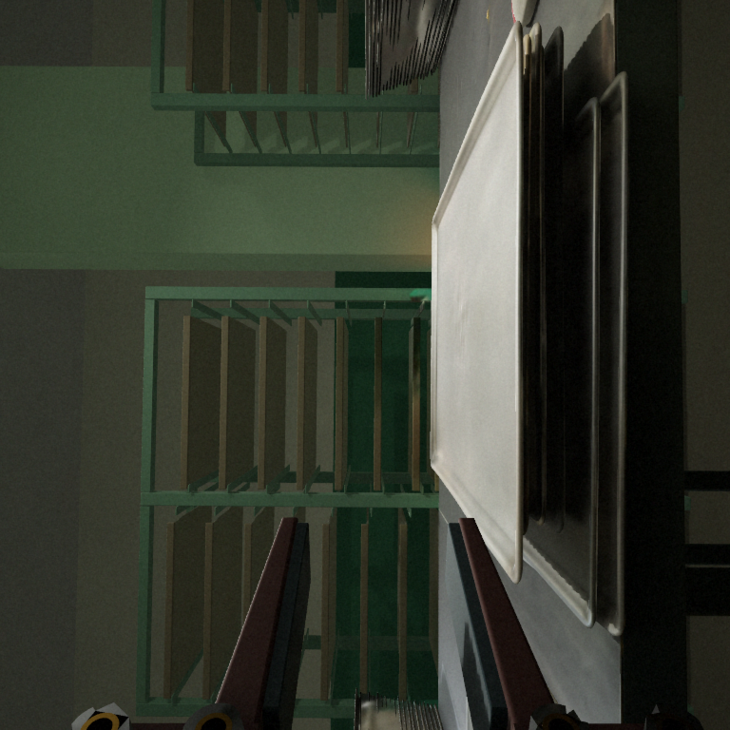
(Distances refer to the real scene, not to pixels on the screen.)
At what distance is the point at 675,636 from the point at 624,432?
13.1cm

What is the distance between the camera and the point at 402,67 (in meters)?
1.262

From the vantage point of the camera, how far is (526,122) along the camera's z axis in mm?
388

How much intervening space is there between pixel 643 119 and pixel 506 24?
37.2 centimetres

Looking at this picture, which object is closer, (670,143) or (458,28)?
(670,143)

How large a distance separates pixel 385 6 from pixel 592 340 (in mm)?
924

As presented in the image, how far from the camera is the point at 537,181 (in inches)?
15.35

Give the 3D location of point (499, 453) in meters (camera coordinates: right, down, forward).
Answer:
(0.092, 0.061, 0.408)

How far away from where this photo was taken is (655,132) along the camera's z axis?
1.203 feet

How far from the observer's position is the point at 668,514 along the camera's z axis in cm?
35.7

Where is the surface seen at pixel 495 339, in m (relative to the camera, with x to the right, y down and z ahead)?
(0.092, -0.018, 0.422)

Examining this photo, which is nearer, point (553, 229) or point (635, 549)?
point (635, 549)

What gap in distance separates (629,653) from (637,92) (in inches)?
13.34

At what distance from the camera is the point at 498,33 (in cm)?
70.1

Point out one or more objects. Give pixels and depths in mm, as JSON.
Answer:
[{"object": "silver baking tray", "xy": [489, 339], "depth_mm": 445}]

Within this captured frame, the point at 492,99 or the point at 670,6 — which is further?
the point at 492,99

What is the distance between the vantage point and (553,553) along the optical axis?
445mm

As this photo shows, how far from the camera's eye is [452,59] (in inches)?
42.71
